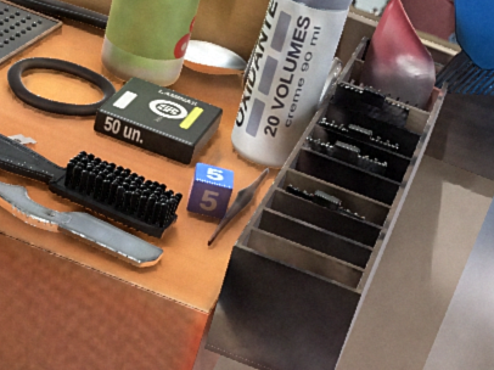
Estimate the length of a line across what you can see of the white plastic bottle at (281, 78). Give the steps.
Real size ≈ 4.4 cm
Edges: (250, 69), (322, 92)
Apparent size = sqrt((322 - 250)^2 + (92 - 69)^2) = 76 px
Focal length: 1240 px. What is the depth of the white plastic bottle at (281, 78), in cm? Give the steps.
Depth = focal length * real size / apparent size = 1240 * 4.4 / 76 = 71.8 cm
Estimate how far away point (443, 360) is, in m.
0.942
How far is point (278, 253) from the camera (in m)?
0.599
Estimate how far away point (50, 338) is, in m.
0.627
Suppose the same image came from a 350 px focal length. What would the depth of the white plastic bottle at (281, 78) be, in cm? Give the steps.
Depth = focal length * real size / apparent size = 350 * 4.4 / 76 = 20.3 cm
